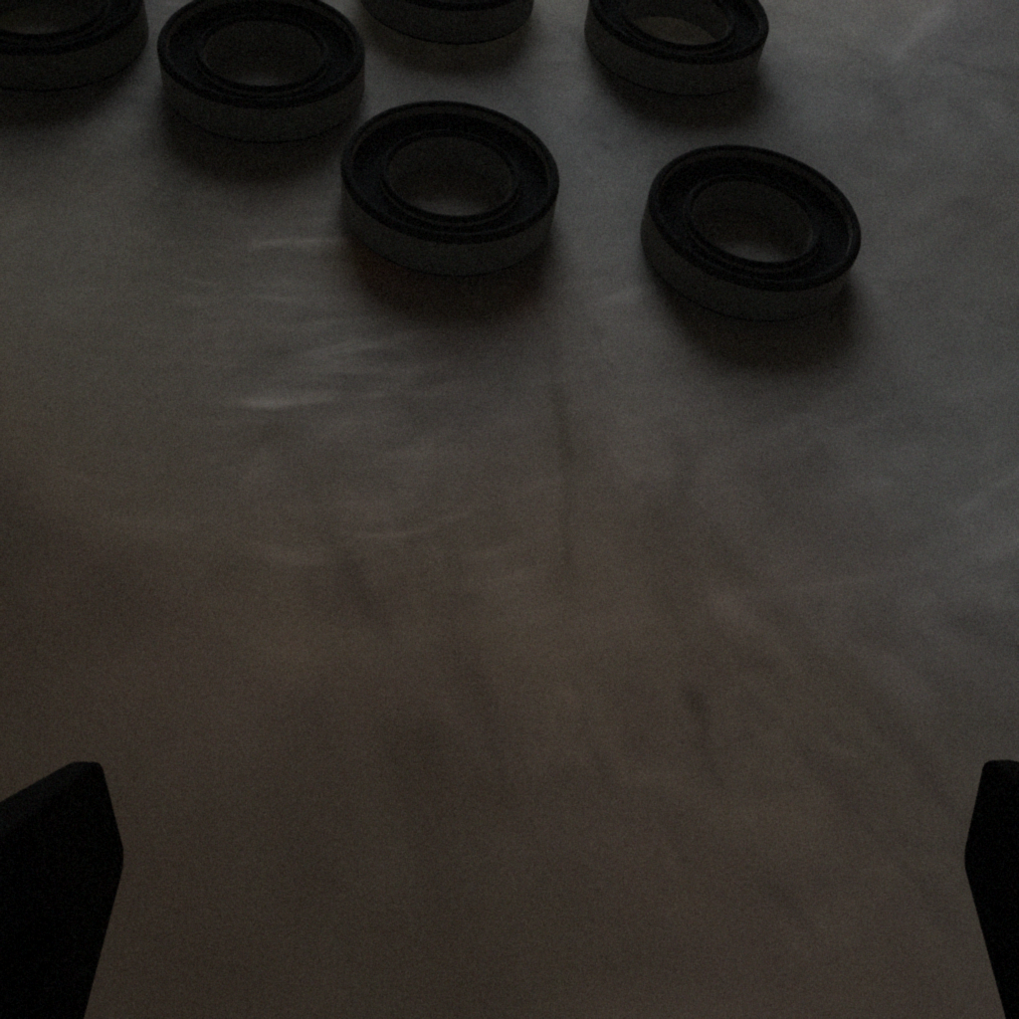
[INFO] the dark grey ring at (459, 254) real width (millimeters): 72
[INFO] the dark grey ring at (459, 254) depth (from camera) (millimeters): 349
